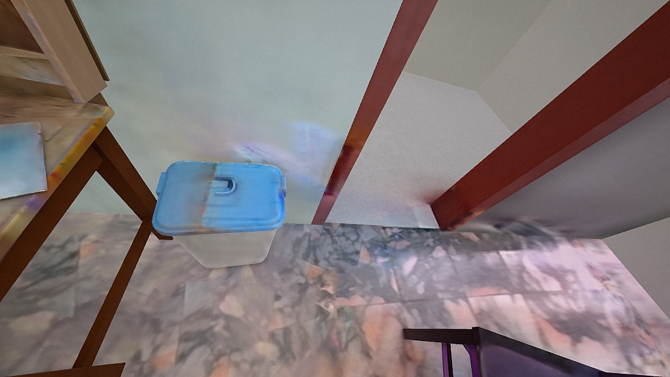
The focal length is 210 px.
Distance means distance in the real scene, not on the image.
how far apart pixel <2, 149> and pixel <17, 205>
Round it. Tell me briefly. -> The 3D distance between pixel <2, 149> and pixel <17, 205> comes to 0.12 m.
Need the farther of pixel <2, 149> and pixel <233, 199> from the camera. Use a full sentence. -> Of the pair pixel <2, 149> and pixel <233, 199>, the one farther out is pixel <233, 199>.
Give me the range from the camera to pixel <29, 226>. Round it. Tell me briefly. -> The depth of pixel <29, 226> is 0.38 m.
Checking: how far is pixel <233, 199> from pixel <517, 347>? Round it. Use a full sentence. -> In the real scene, pixel <233, 199> and pixel <517, 347> are separated by 0.90 m, point to point.
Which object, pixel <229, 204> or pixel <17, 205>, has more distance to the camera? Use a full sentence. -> Measured from the camera, the farther of pixel <229, 204> and pixel <17, 205> is pixel <229, 204>.
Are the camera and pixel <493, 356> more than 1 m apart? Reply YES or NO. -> NO
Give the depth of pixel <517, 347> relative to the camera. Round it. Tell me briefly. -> Along the camera's viewing axis, pixel <517, 347> is 0.60 m out.
